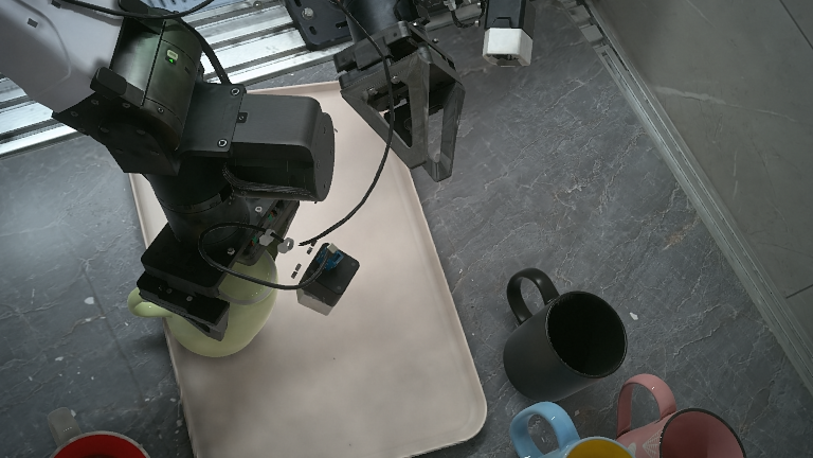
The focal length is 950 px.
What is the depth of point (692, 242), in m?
1.06
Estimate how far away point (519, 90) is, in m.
1.06
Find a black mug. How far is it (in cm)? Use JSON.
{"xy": [570, 327], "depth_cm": 92.9}
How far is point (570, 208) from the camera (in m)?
1.02
